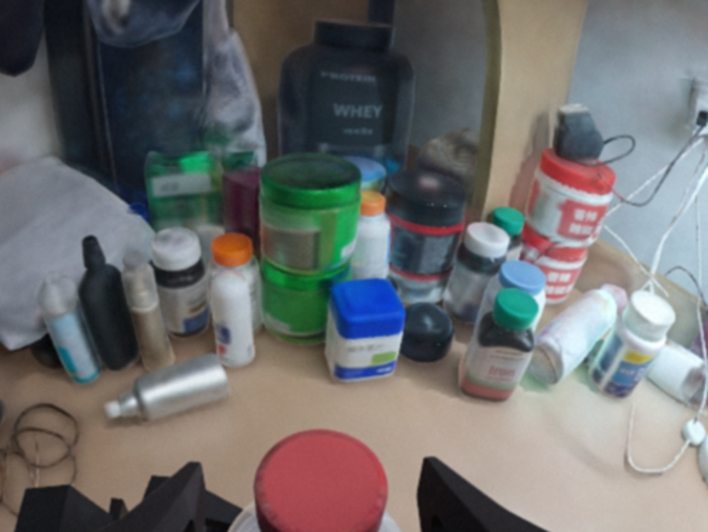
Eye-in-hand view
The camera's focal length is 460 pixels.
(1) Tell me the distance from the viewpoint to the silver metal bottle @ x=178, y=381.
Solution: 0.382 metres
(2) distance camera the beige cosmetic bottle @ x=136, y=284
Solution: 0.369 metres
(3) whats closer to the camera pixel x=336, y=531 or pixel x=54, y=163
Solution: Pixel x=336, y=531
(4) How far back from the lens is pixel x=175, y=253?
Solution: 0.412 metres
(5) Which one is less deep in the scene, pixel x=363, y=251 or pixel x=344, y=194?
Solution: Pixel x=344, y=194
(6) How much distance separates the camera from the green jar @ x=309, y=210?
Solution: 0.395 metres
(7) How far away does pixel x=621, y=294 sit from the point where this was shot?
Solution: 0.531 metres
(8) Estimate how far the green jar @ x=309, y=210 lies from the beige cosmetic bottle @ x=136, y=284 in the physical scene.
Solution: 0.164 metres
